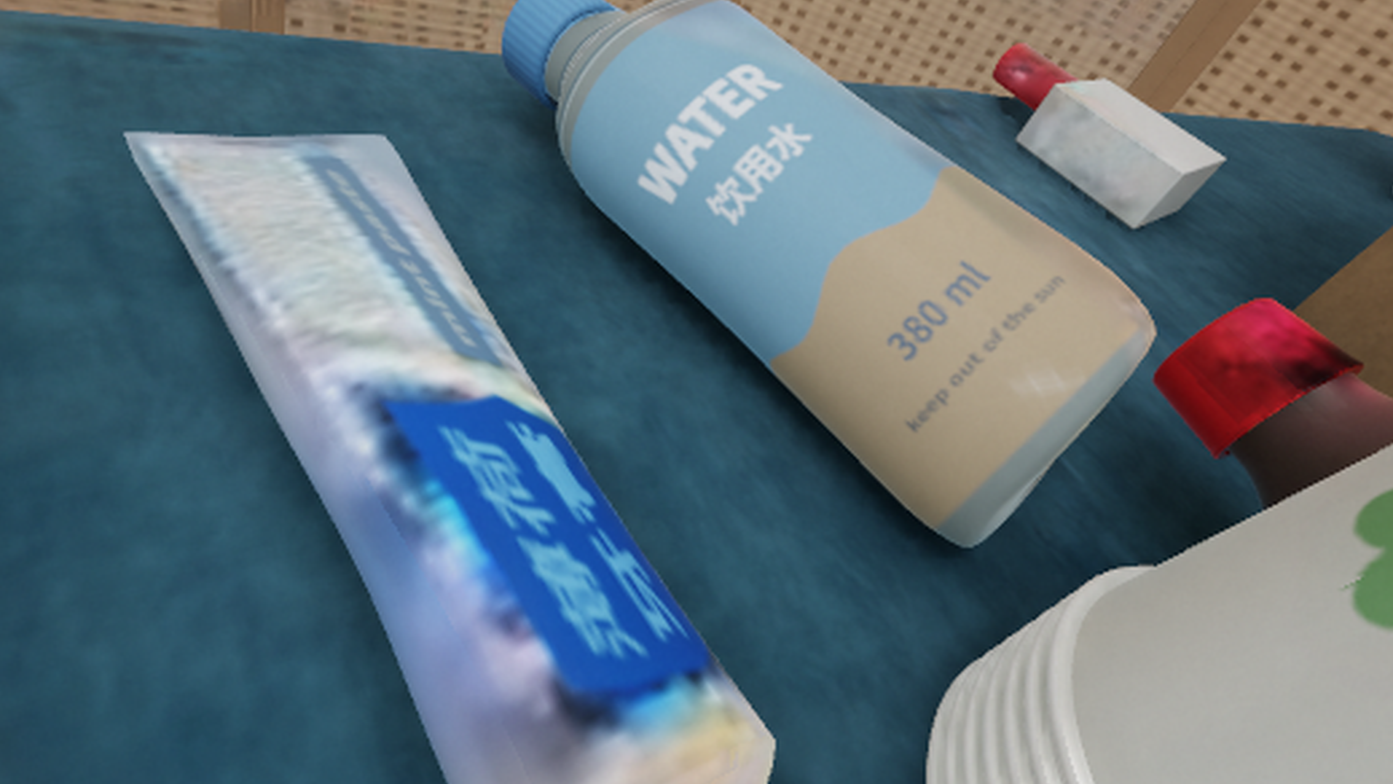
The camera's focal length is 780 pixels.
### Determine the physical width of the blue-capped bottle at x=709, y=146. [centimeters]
5.4 cm

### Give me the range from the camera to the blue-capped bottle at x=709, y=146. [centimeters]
15.9 cm

